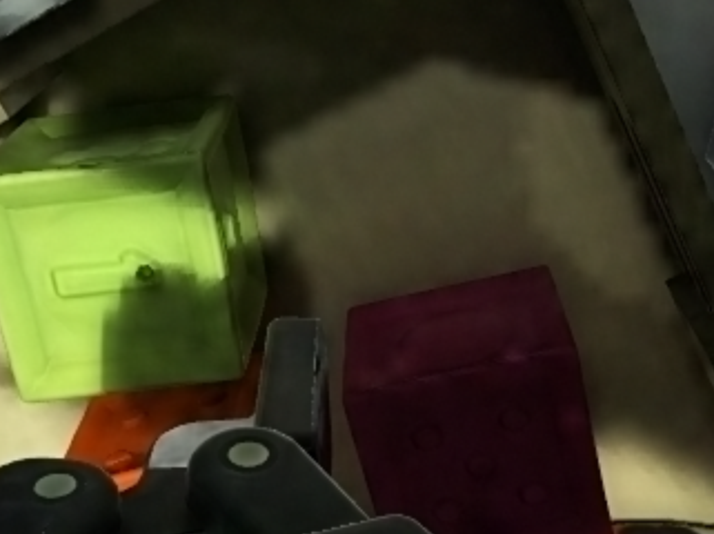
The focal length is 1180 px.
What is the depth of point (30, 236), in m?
0.260
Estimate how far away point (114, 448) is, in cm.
30.5
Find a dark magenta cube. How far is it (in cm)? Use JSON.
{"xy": [432, 366], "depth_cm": 27.9}
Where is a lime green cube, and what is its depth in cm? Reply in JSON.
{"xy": [83, 248], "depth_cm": 26.1}
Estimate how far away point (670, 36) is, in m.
0.288
